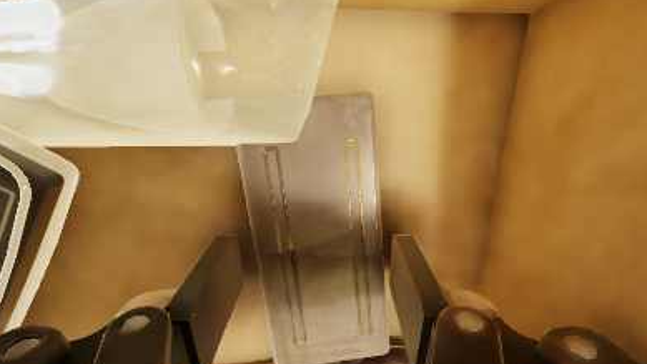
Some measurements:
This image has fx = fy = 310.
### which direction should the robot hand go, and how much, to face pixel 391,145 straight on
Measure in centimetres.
2.7 centimeters right; 3.6 centimeters up

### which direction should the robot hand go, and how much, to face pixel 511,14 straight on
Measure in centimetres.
6.6 centimeters right; 7.7 centimeters up

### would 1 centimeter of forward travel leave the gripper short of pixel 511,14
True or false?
True

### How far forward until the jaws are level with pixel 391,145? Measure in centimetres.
1.4 centimeters

